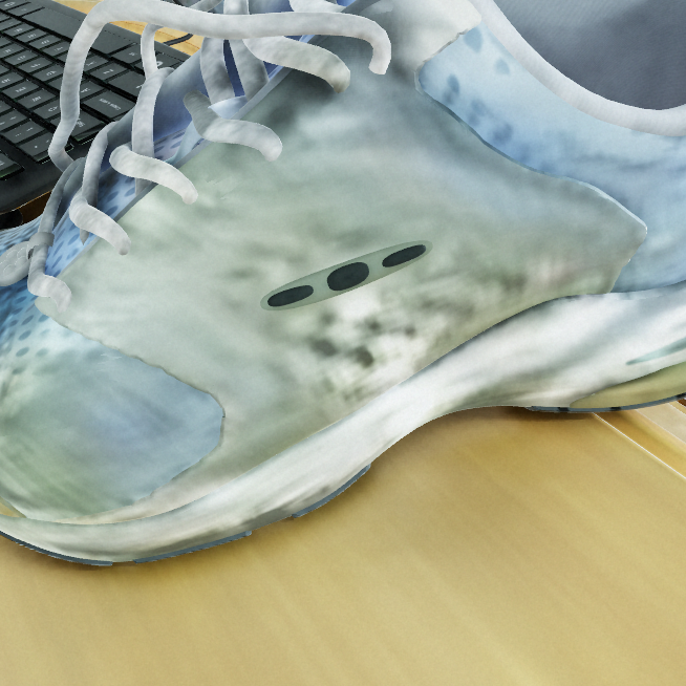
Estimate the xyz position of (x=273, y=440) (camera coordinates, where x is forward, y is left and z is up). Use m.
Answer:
(0.140, 0.016, -0.022)

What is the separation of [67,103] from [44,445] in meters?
0.072

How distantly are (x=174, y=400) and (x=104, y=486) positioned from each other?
25 mm

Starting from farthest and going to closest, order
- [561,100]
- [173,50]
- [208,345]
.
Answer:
[173,50]
[208,345]
[561,100]

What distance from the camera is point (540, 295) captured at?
0.445 feet

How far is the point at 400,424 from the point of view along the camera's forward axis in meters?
0.155

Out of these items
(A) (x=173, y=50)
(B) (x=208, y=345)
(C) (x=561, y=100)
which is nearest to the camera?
(C) (x=561, y=100)

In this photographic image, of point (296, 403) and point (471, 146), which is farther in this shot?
point (296, 403)

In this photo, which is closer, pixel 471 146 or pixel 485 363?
pixel 471 146

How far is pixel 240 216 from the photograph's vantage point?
0.396 feet

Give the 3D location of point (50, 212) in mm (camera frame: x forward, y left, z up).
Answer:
(149, 73, 32)

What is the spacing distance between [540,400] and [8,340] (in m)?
0.131

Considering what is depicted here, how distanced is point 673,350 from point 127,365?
12.9 cm

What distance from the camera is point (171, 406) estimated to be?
0.431 feet

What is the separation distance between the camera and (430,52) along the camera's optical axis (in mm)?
106

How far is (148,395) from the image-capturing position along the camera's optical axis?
5.12 inches

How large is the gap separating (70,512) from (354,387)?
0.232ft

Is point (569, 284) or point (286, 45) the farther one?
point (569, 284)

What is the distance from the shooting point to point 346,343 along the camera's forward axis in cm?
13.3

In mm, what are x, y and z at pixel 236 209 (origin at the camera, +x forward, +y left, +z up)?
(120, 21, 27)

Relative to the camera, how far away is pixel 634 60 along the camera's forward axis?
16.3 centimetres

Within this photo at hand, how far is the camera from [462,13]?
101mm

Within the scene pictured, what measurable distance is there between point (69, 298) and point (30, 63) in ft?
0.866
